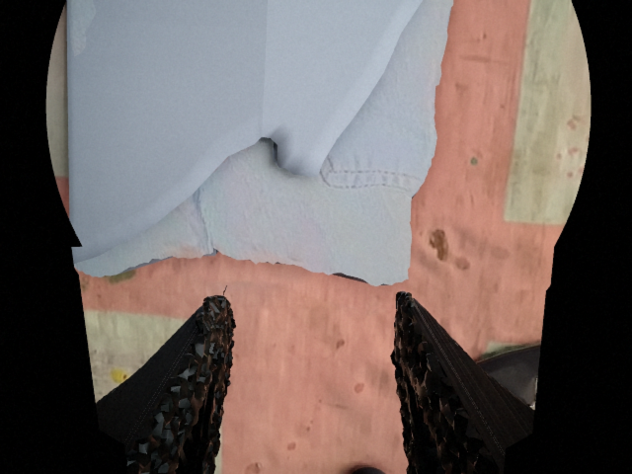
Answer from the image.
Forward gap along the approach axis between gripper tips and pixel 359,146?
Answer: Approximately 12.0 centimeters
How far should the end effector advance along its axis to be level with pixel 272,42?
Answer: Approximately 13.8 centimeters
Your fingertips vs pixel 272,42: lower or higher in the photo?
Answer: Lower
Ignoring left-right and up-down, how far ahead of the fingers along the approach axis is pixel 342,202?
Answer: Approximately 10.7 centimeters
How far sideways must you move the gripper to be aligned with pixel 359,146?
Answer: 2.2 centimeters right
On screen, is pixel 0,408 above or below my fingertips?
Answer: Below
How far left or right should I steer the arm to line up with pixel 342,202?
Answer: 1.4 centimeters right
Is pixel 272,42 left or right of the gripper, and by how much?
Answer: 1.9 centimeters left
